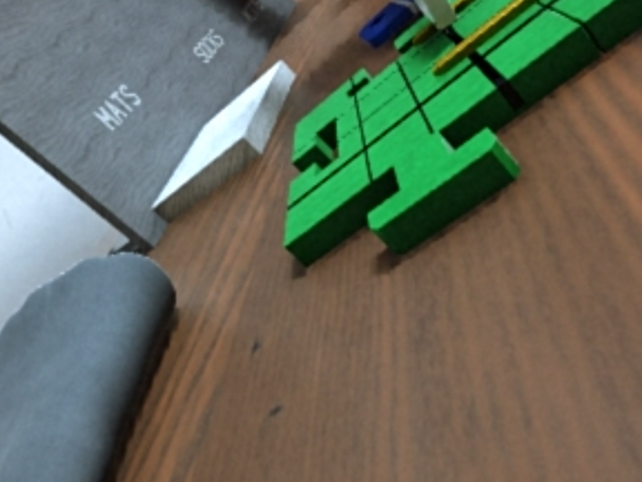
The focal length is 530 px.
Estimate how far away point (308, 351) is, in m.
0.175
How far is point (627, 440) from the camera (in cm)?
9.0
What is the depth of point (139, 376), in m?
0.235
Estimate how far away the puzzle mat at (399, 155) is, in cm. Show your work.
Real size ≈ 13.0 cm
Opposite edges: (287, 251), (563, 17)
Size in the image = √((563 − 287)² + (251 − 17)²) = 362 px
Depth = focal length × real size ÷ size in the image = 530 × 13.0 ÷ 362 = 19.0 cm
